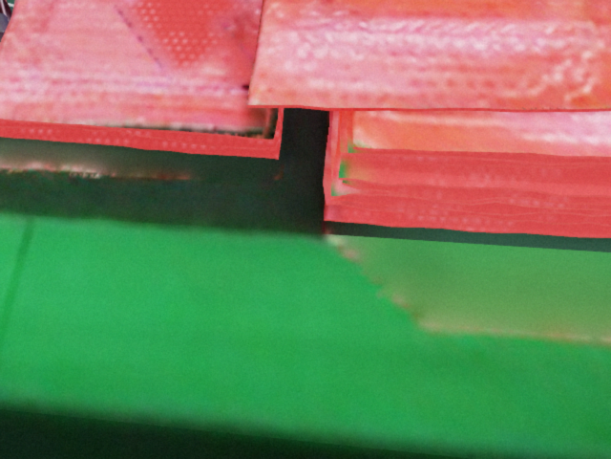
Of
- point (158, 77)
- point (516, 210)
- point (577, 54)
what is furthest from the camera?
point (158, 77)

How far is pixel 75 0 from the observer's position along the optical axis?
433mm

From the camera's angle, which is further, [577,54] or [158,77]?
[158,77]

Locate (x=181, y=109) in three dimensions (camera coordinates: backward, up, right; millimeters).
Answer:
(-393, 79, -82)

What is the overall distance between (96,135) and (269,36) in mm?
159

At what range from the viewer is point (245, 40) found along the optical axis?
0.41 m

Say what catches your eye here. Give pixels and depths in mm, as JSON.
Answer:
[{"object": "red bubble sleeve", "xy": [387, 126], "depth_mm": 319}]

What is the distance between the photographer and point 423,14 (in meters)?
0.33

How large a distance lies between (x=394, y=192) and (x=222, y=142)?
0.12 m

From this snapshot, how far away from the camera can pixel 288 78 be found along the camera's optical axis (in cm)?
32.6

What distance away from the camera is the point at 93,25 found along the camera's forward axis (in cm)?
42.4

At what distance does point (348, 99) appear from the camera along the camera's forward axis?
0.32m

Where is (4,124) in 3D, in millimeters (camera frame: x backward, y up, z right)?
(-419, 74, -213)

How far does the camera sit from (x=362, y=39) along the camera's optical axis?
1.086ft

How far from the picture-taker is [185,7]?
42.2 cm

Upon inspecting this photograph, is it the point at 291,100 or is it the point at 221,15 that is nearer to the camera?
the point at 291,100

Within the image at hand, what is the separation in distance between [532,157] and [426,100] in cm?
6.3

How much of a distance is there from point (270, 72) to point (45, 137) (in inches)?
7.74
